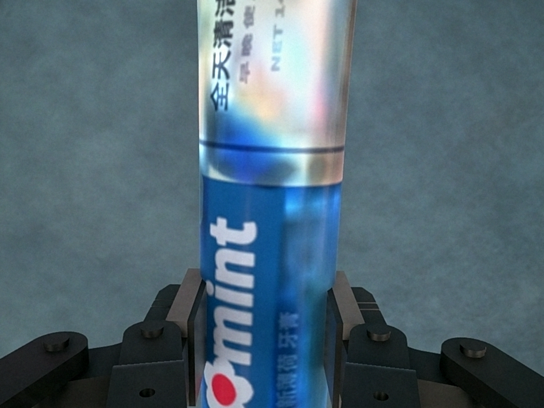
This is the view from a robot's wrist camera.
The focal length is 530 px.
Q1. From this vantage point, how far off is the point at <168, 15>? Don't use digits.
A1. two hundred forty-six millimetres

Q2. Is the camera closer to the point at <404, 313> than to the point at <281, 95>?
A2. no

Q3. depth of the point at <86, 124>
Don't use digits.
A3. two hundred fifty-seven millimetres

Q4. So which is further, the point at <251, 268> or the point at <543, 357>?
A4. the point at <543, 357>

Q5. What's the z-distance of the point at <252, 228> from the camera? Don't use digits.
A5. one hundred thirty-one millimetres

